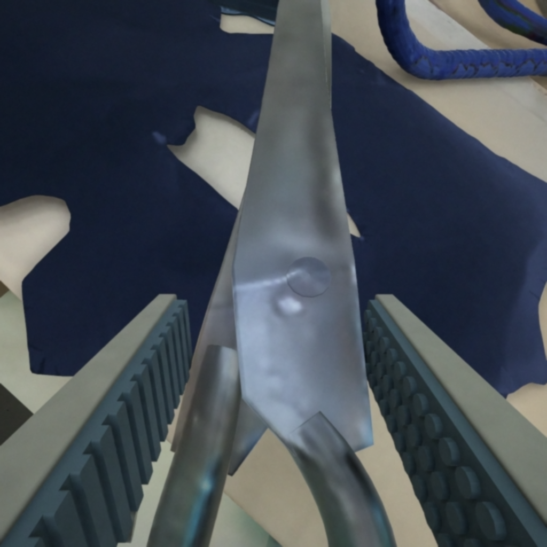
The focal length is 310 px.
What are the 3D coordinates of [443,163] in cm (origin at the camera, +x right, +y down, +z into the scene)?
(13.7, -8.9, 25.2)

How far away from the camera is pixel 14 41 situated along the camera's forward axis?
0.668 ft

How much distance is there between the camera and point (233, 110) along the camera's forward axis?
22.3 cm

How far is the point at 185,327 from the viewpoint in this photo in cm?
7.5

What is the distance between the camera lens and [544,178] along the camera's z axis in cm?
27.2

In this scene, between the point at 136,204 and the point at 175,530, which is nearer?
the point at 175,530

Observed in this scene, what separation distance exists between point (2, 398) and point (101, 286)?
86.0 cm

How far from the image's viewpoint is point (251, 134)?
22.7 cm

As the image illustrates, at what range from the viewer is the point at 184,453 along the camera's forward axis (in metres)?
0.069

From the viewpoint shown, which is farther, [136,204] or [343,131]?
[343,131]

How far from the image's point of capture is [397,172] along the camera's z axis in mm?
241

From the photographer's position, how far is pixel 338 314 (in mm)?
78

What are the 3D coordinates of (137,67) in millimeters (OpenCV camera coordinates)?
(-94, -143, 217)

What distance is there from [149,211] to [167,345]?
151mm

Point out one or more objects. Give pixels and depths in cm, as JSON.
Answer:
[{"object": "metal scissors", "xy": [265, 342], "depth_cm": 7.5}, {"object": "blue steam hose", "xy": [449, 65], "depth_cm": 26.4}]

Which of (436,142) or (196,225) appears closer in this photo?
(196,225)

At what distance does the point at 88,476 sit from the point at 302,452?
0.044 m
